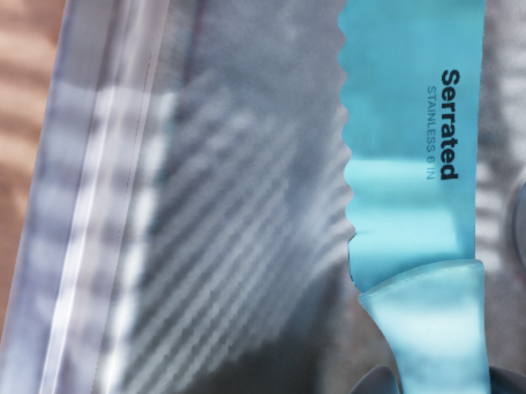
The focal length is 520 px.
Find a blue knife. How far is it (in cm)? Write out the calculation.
Position in the image: (431, 228)
Edges: (350, 158), (476, 157)
Size in pixels = sqrt((476 - 350)^2 + (158 - 157)^2) = 126 px
Actual size: about 3.3 cm
Distance = focal length * actual size / size in pixels = 520 * 3.3 / 126 = 13.6 cm
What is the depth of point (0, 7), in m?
0.185
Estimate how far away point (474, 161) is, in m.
0.137
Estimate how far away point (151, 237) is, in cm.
16.4
